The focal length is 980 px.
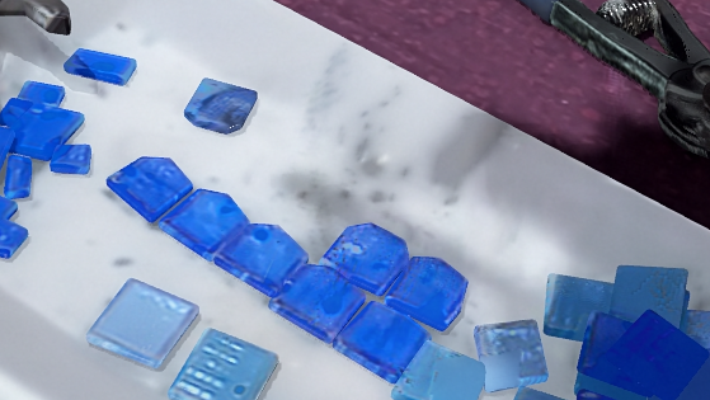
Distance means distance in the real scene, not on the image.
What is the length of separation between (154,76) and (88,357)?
108 millimetres

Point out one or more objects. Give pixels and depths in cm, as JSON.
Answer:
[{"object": "light blue tile", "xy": [456, 396], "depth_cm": 25.6}, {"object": "pale blue tile", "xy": [140, 326], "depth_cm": 26.2}, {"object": "bright blue tile", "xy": [5, 240], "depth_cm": 27.6}]

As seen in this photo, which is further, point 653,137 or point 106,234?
point 653,137

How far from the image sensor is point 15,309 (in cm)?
26.5

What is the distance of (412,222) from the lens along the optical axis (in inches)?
11.73

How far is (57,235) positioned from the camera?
283mm

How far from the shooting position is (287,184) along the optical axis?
0.304 m

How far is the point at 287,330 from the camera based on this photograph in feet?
0.883

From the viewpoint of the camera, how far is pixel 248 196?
299mm

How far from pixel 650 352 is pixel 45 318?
0.159 metres

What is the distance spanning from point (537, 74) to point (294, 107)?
0.094 metres

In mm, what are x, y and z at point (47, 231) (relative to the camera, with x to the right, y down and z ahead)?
(-86, 9, 284)

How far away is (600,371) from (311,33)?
144mm

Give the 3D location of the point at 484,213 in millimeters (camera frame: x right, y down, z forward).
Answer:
(40, 4, 299)

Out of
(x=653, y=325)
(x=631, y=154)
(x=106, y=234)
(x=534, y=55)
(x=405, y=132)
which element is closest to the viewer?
(x=653, y=325)

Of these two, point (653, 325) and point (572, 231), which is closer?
point (653, 325)

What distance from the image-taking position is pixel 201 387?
0.824 ft

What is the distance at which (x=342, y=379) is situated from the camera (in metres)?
0.261
